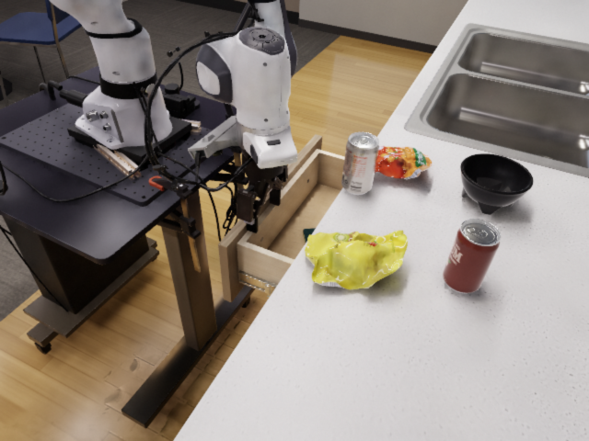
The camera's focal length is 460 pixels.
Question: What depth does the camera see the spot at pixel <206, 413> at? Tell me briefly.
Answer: Approximately 540 millimetres.

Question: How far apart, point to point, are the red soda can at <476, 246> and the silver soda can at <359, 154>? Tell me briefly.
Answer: About 265 millimetres, straight-line.

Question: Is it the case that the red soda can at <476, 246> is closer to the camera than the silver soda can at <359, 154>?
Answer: Yes.

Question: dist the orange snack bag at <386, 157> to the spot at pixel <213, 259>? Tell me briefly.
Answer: 1176 millimetres

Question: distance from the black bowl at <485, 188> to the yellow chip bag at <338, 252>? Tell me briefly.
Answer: Looks like 296 millimetres.

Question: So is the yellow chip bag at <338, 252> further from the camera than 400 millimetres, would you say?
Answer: Yes.

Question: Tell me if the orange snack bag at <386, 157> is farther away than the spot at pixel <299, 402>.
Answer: Yes.

